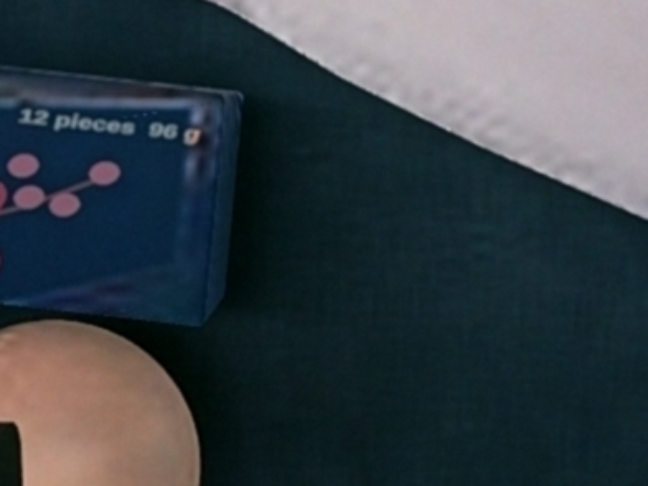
Input: At what distance from the camera does point (150,336) appear?
Output: 30.9 cm
Input: How far back from the lens is point (521,126)?
Output: 29.5 cm
Input: Distance of the dark blue patterned box located at (35,203) relative to point (383,134)?
Output: 8.1 cm
Input: Using depth, how far is point (582,262) from point (314,246)?
Output: 6.3 cm
